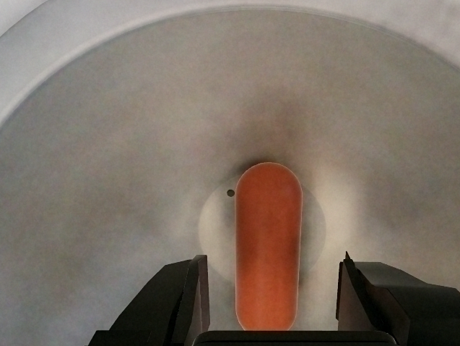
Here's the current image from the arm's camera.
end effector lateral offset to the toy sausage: 0.2 centimetres left
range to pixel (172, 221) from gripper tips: 4.6 centimetres
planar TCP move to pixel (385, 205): 3.9 centimetres right, 1.7 centimetres up
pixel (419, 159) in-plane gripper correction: 4.3 centimetres right, 3.7 centimetres up
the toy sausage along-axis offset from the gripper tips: 0.5 centimetres
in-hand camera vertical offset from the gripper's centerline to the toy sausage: 1.6 centimetres up
